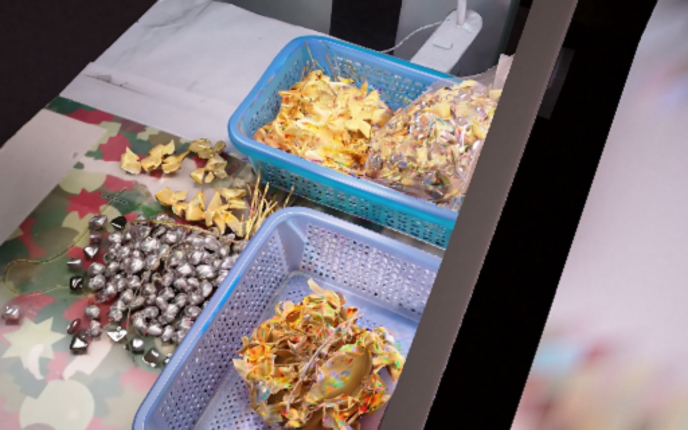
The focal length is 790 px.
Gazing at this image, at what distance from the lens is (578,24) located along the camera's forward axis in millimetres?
2404

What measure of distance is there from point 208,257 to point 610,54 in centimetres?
188.0

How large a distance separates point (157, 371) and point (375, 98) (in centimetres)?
36.7

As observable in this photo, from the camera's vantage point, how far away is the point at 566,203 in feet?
6.229

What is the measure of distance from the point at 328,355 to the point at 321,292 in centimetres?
6.3

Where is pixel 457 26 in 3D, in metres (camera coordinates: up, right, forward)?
(0.243, 0.146, 1.024)

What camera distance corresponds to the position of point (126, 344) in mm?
694

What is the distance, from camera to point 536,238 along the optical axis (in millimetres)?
1816

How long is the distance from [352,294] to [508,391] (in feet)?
2.932

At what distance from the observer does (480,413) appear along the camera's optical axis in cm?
151.0

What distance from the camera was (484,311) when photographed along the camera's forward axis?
1.668 m

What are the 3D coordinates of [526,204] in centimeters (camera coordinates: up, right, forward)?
(2.4, 43.2, 188.4)

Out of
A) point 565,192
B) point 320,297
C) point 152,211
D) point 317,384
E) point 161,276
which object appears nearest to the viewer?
point 317,384

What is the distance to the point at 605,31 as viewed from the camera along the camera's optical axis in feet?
7.850

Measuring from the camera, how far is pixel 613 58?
7.564 feet

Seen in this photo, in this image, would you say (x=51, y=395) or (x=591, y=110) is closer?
(x=51, y=395)

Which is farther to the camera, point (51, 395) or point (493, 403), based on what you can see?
point (493, 403)
